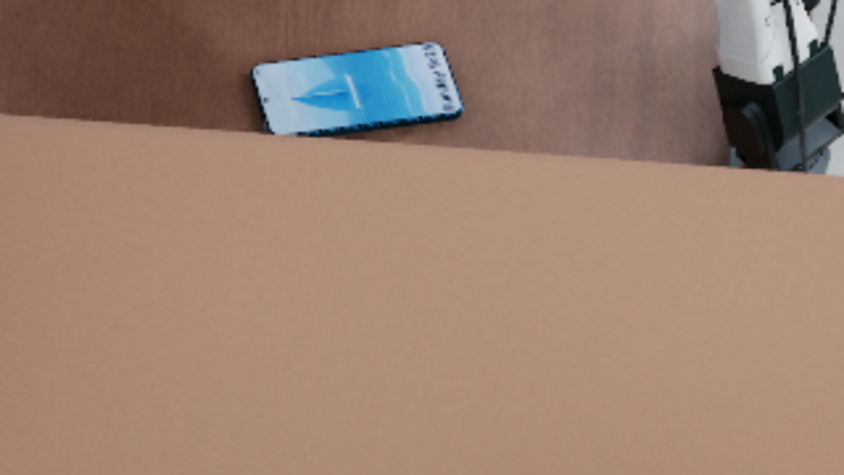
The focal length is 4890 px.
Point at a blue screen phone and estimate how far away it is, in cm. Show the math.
Pixel: (425, 98)
Opposite edges: (258, 104), (455, 79)
Size in the image = √((455 − 258)² + (104 − 79)²) = 199 px
Real size ≈ 15.9 cm
Distance = focal length × real size / size in the image = 4890 × 15.9 / 199 = 390.7 cm
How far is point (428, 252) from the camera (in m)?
2.913
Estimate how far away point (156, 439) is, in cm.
307.1
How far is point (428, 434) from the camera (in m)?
3.048
